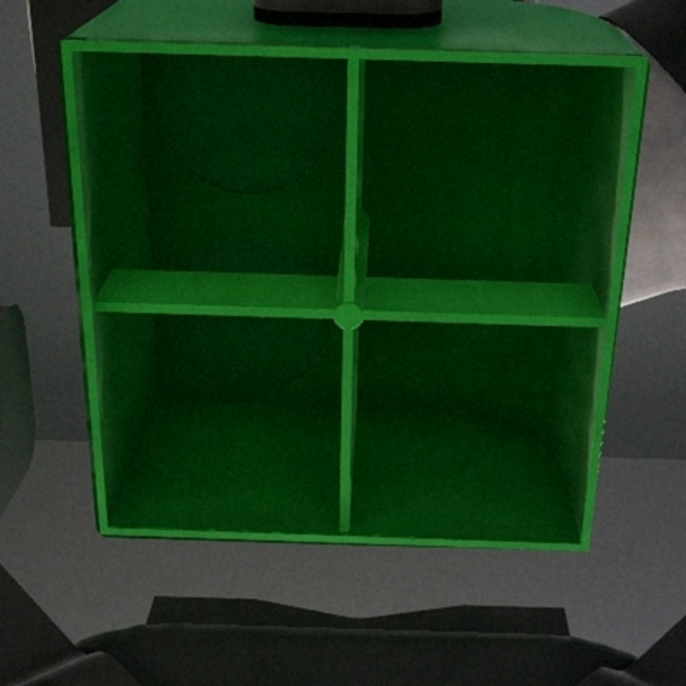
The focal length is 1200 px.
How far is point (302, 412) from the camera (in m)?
0.183
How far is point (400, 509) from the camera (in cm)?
15.9
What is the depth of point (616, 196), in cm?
13.7
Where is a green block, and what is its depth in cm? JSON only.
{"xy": [286, 232], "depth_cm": 17.4}
